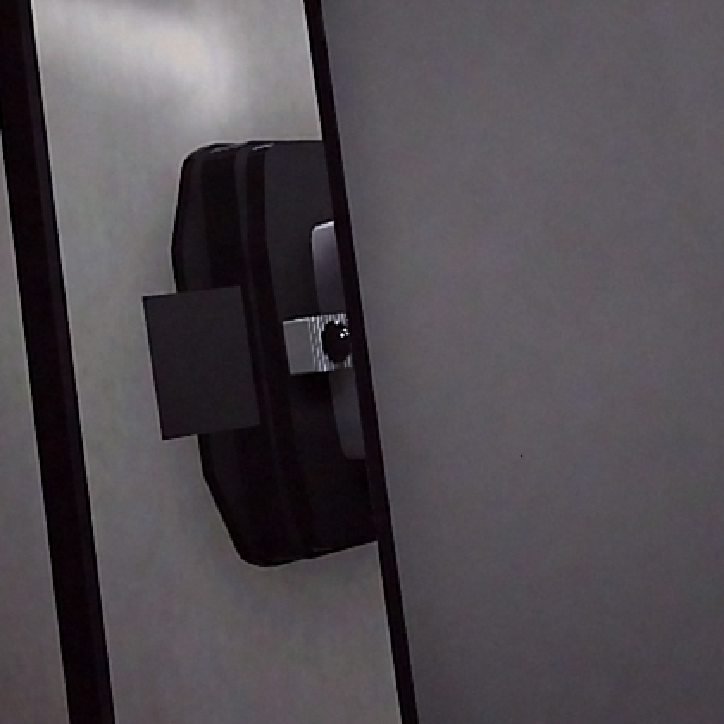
the spot at 288,404 range from camera: 2.75 meters
the spot at 428,383 depth from viewpoint: 1.92 meters
measured depth of the spot at 314,205: 2.83 meters
the spot at 428,383 to the spot at 681,274 dist: 0.26 meters
nearer to lens (the spot at 259,321 / the spot at 681,274): The spot at 681,274
